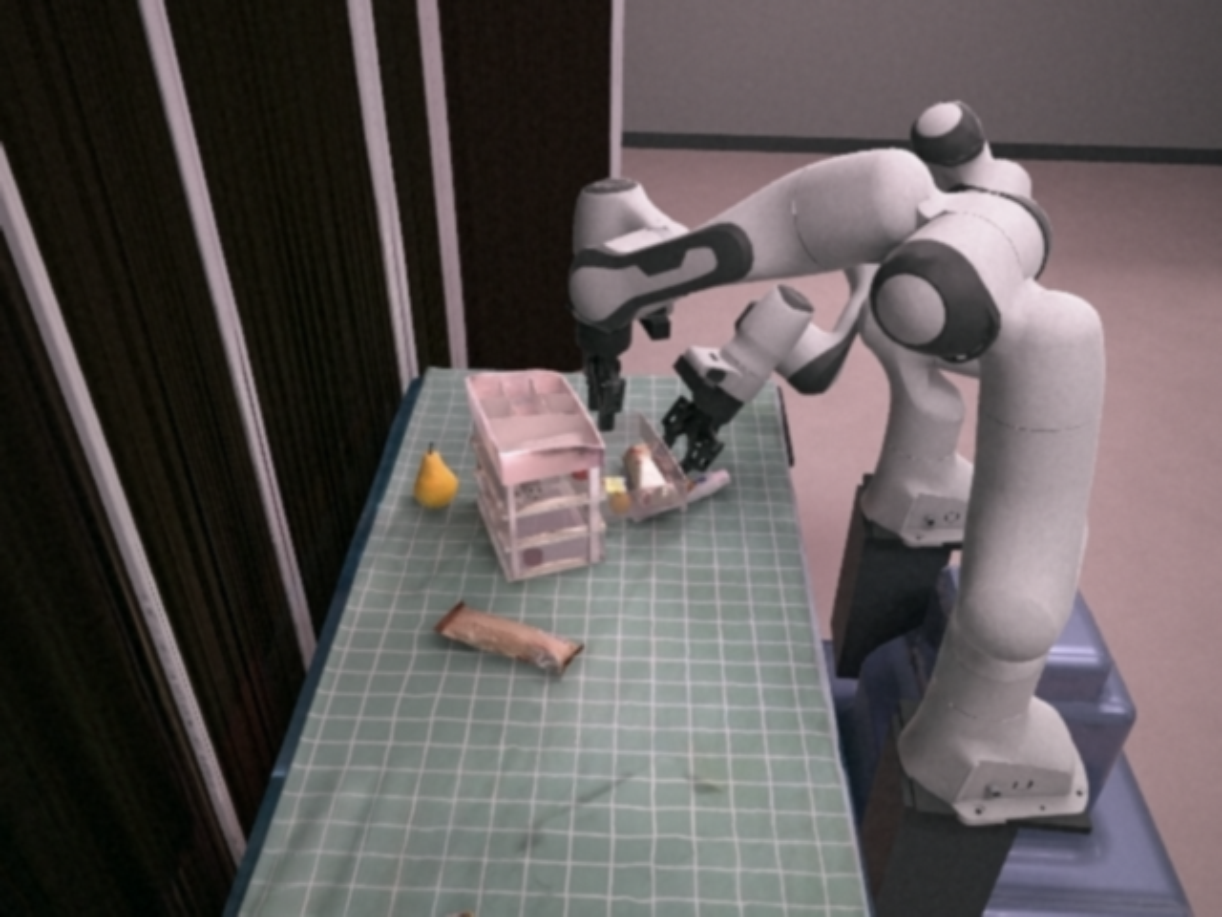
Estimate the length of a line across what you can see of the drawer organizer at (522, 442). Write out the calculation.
True size ≈ 30.7 cm
Opposite edges: (556, 372), (597, 563)
Size in pixels = √((597 - 556)² + (563 - 372)²) = 195 px
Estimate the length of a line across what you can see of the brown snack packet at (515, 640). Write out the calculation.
True size ≈ 19.1 cm
Opposite edges: (444, 615), (571, 660)
Size in pixels = √((571 - 444)² + (660 - 615)²) = 135 px
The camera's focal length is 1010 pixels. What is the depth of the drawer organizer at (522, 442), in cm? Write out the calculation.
Distance from the camera = focal length · true size / size in pixels = 1010 · 30.7 / 195 = 159.0 cm
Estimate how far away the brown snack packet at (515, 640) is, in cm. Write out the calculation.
Distance from the camera = focal length · true size / size in pixels = 1010 · 19.1 / 135 = 142.9 cm
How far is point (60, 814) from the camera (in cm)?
111.7
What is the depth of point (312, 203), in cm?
165.3
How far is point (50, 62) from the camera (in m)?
0.945
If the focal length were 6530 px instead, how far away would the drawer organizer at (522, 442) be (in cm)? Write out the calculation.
Distance from the camera = focal length · true size / size in pixels = 6530 · 30.7 / 195 = 1028.1 cm
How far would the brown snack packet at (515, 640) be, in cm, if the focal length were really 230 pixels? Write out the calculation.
Distance from the camera = focal length · true size / size in pixels = 230 · 19.1 / 135 = 32.5 cm
